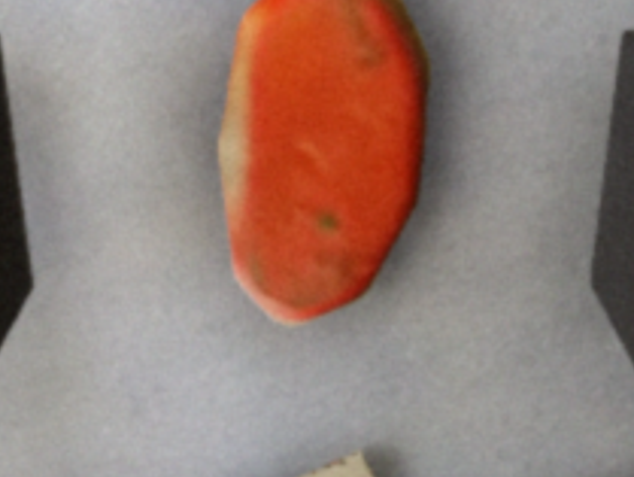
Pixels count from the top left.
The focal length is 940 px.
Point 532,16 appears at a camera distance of 4.3 inches.
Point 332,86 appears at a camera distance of 4.0 inches.
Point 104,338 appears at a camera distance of 4.6 inches.
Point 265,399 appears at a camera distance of 4.7 inches.
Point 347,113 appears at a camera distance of 4.1 inches.
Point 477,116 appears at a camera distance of 4.4 inches.
